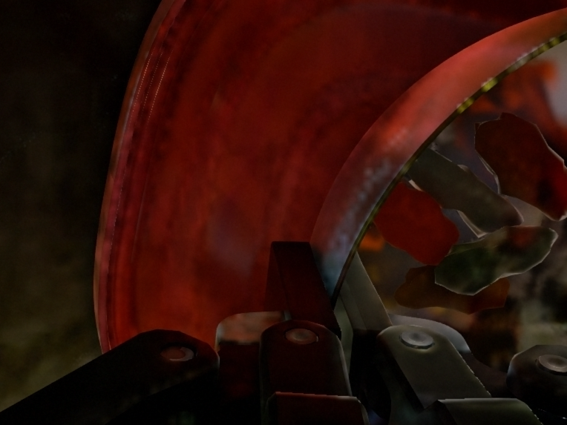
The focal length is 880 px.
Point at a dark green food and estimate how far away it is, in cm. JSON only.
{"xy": [479, 258], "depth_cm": 20.4}
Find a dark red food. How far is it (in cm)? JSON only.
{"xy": [533, 161], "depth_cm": 20.1}
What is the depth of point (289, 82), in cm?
20.7
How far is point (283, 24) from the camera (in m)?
0.202
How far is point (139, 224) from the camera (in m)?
0.214
